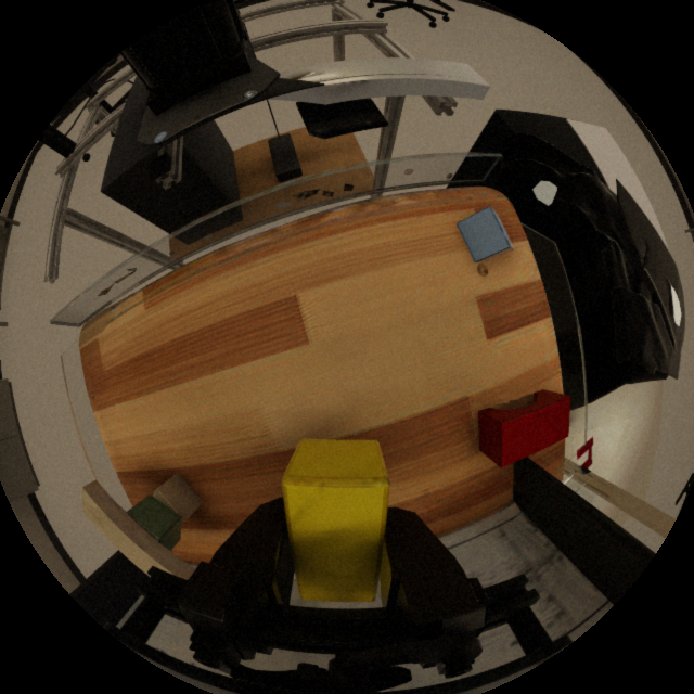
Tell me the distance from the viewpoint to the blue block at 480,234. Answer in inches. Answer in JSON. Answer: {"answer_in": 5.4}
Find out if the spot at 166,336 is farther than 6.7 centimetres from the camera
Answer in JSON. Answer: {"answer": true}
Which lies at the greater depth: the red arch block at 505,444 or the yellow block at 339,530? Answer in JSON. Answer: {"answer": "red arch block"}
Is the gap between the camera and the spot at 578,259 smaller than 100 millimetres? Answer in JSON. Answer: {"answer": false}
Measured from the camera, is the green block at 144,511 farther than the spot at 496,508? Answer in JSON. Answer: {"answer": false}
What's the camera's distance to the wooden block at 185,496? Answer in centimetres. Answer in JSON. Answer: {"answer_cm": 13.9}
